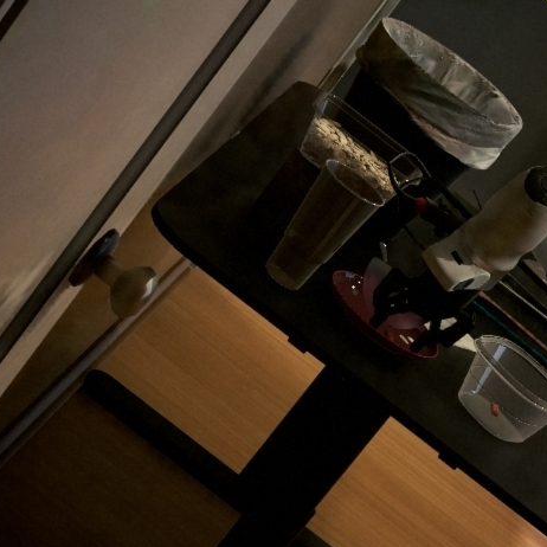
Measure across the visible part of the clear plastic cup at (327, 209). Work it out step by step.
True span: about 18.6 cm
Opposite edges: (267, 271), (362, 175)
Span in the image = sqrt((362 - 267)^2 + (271 - 175)^2) = 135 px
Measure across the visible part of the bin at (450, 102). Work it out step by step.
True span: about 27.4 cm
Opposite edges: (371, 33), (503, 148)
Span in the image = sqrt((503 - 371)^2 + (148 - 33)^2) = 175 px
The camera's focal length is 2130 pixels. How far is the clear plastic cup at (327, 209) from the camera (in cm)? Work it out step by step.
Distance = focal length * true span / span in the image = 2130 * 18.6 / 135 = 293.5 cm
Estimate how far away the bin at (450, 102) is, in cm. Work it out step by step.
Distance = focal length * true span / span in the image = 2130 * 27.4 / 175 = 333.5 cm
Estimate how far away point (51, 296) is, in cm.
197.8
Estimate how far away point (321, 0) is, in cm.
316.3
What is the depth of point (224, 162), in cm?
321.3
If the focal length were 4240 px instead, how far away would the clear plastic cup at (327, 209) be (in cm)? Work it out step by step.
Distance = focal length * true span / span in the image = 4240 * 18.6 / 135 = 584.2 cm
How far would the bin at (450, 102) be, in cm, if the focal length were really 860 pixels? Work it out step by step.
Distance = focal length * true span / span in the image = 860 * 27.4 / 175 = 134.7 cm
